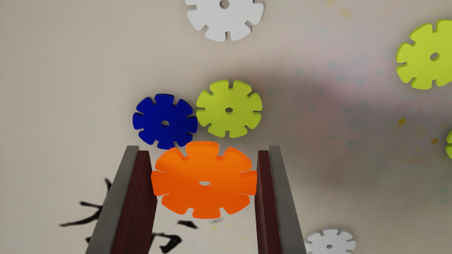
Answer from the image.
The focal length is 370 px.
lateral correction for the blue snowflake block seen at column 170, row 133 ... Left.
hand lateral shift for the white snowflake block seen at column 223, row 17 ... Right by 0.6 cm.
the lime snowflake block seen at column 225, row 118 lateral offset from the fingertips ... Right by 0.6 cm.
